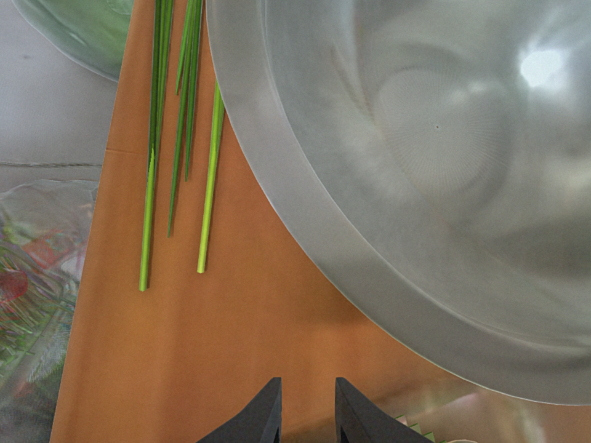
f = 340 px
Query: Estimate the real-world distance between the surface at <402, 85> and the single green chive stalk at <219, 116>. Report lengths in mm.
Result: About 144 mm.
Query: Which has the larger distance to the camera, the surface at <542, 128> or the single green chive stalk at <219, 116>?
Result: The surface at <542, 128>.
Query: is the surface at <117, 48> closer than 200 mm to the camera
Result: No.
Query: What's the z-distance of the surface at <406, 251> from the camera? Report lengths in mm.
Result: About 238 mm.
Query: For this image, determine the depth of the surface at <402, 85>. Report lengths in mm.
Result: About 265 mm.
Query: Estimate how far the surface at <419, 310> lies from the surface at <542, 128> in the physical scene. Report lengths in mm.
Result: About 256 mm.
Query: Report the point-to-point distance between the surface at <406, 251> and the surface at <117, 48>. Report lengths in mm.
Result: About 454 mm.
